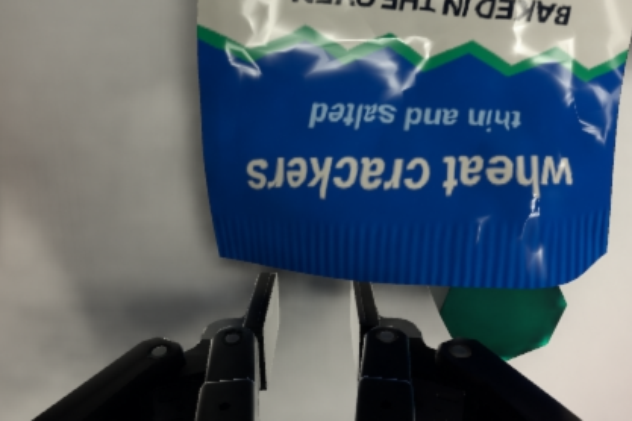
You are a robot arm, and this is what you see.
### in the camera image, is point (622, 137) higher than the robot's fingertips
yes

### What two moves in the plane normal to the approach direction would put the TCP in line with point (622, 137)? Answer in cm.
right by 11.6, then up by 5.6

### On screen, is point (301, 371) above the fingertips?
no

